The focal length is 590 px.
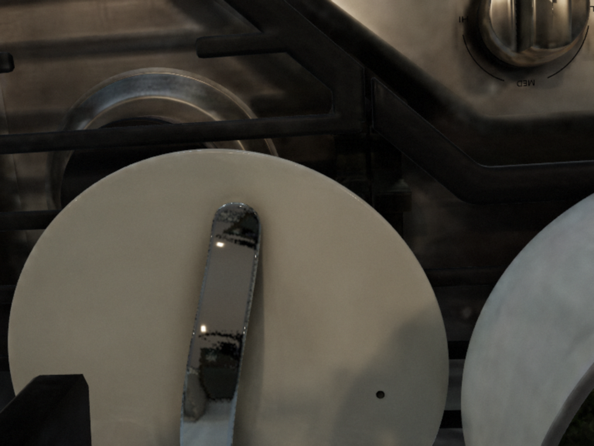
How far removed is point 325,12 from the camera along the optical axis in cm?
27.2

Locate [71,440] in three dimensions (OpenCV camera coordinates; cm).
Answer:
(-3.1, 3.0, 8.2)

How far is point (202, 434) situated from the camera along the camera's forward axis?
241 mm

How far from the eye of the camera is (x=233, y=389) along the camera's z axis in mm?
235

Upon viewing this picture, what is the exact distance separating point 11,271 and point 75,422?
28.8cm

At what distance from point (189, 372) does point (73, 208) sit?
0.285 ft

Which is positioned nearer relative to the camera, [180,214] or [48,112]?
[180,214]

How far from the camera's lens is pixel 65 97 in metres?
0.319

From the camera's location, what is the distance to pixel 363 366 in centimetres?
25.9

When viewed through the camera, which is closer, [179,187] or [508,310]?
[508,310]

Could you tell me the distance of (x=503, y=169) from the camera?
24.7 cm

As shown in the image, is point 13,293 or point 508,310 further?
point 13,293

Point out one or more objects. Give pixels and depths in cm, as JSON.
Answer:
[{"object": "hob grate", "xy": [315, 56], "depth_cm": 24.3}]

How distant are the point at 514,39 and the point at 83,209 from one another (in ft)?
0.638

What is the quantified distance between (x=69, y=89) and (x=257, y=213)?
0.476 ft

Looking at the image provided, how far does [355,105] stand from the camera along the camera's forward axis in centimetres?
24.6

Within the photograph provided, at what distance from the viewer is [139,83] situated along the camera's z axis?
31.2 centimetres

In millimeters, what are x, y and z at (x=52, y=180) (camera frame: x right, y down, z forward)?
(-136, -24, 328)
